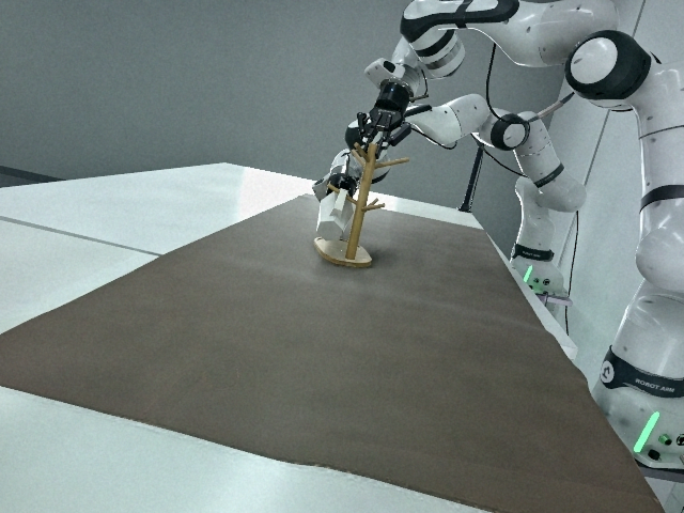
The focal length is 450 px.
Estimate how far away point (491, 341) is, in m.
0.791
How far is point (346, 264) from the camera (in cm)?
107.4
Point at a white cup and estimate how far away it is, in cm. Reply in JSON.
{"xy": [335, 211], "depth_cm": 102.1}
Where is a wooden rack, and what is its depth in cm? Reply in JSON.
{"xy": [347, 258], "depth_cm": 109.3}
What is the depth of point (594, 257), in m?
2.173
